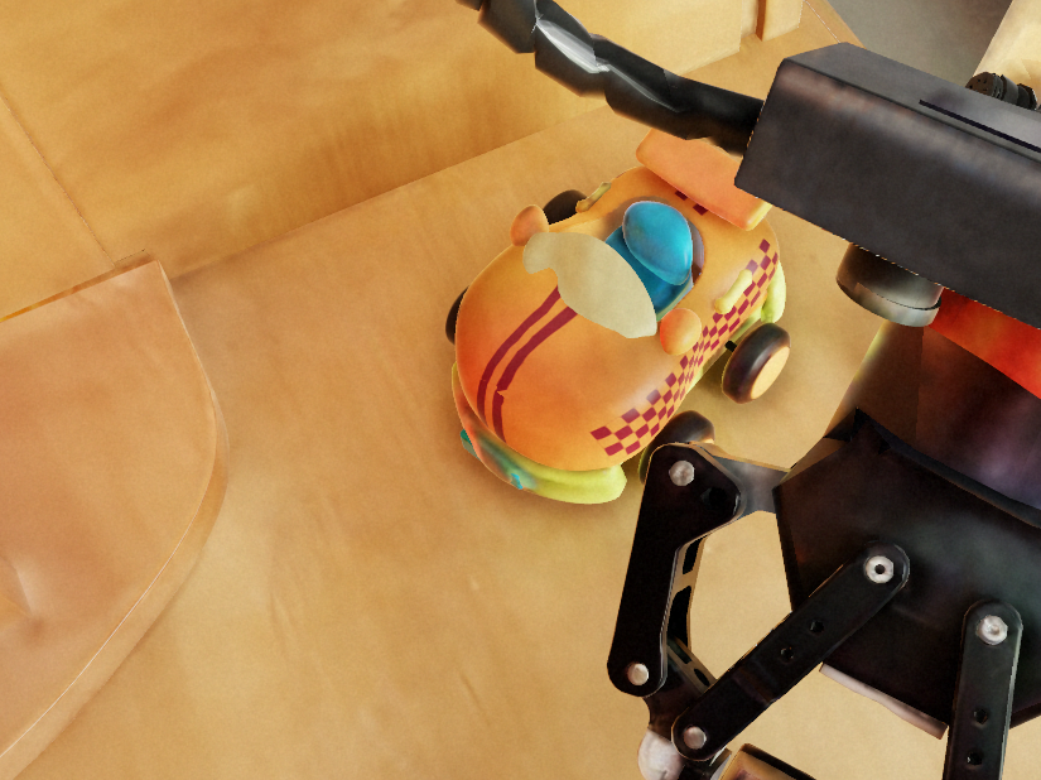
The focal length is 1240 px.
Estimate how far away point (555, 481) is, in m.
0.39
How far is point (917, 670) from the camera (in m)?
0.27
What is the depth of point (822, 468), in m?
0.27
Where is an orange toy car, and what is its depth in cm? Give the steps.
Pixel: (587, 341)
Endpoints: (461, 424), (772, 229)
Size in pixels = √((772 − 461)² + (424 − 229)²) = 367 px
Physical size ≈ 11.7 cm
Distance from the camera = focal length × physical size / size in pixels = 1240 × 11.7 / 367 = 39.5 cm
